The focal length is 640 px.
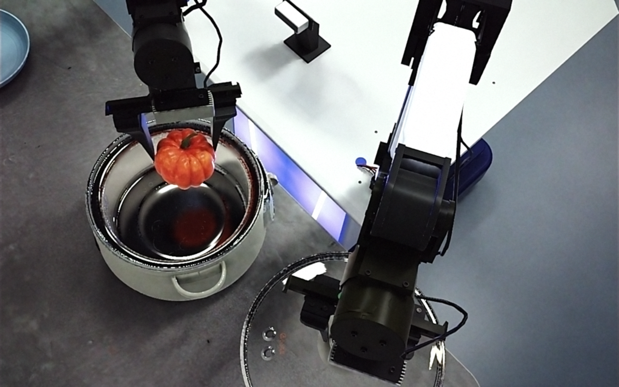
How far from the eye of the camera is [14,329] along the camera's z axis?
2.947 feet

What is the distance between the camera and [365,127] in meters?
1.096

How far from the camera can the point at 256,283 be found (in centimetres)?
95.6

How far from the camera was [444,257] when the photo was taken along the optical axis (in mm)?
1827

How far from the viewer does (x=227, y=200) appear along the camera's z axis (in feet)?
3.167

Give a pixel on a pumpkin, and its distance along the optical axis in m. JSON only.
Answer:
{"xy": [184, 151], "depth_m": 0.837}

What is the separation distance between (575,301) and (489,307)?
249 mm

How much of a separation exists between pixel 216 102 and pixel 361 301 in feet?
1.283

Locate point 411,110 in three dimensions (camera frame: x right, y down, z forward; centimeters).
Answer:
(8.5, -6.9, 53.2)

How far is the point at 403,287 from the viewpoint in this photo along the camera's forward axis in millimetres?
502

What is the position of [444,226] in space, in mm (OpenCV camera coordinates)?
(105, 25, 495)

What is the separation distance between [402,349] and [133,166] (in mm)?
576

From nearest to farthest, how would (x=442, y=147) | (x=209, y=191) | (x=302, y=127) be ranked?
(x=442, y=147) < (x=209, y=191) < (x=302, y=127)

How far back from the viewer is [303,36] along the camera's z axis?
1.119 metres

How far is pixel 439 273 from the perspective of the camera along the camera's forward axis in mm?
1803

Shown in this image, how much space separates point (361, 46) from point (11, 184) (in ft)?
2.104

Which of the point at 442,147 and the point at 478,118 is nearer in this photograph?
the point at 442,147

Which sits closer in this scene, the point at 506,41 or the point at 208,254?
the point at 208,254
